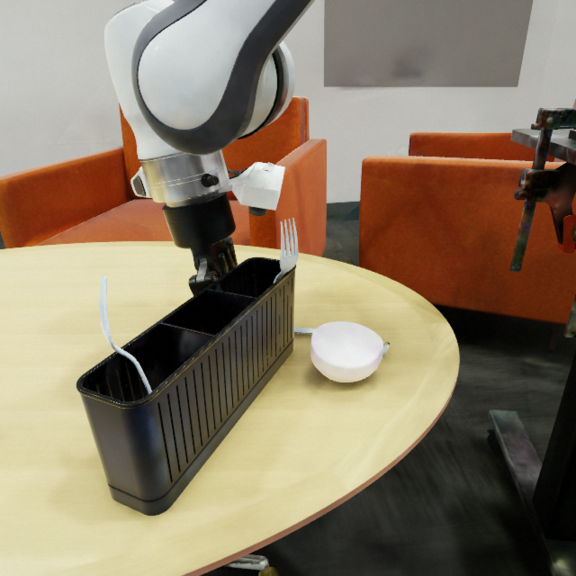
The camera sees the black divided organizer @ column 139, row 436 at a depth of 294 millimeters.
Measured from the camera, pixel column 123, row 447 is 304 millimeters away.
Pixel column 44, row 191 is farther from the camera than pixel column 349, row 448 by 949 millimeters.
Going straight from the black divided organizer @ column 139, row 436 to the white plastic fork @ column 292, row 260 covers 230 millimeters.
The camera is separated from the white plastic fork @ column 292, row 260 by 453 millimeters.
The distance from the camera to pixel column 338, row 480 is 355 millimeters.
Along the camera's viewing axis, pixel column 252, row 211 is 454 millimeters out.
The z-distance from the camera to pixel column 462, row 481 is 1003 millimeters.
